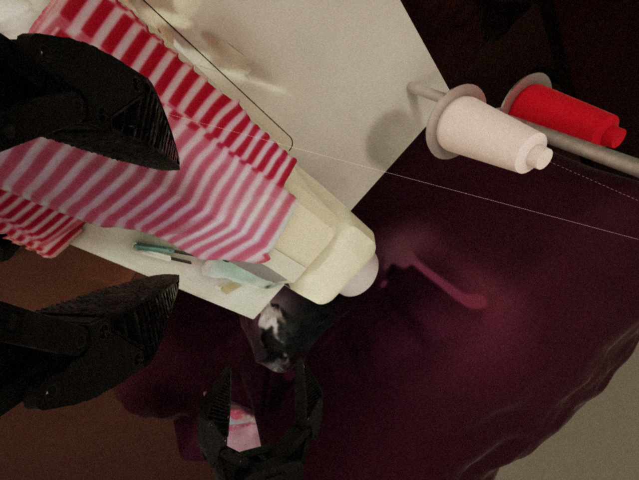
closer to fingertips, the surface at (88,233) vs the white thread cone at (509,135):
the white thread cone at (509,135)
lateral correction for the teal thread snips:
8in to the left
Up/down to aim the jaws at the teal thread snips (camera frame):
down
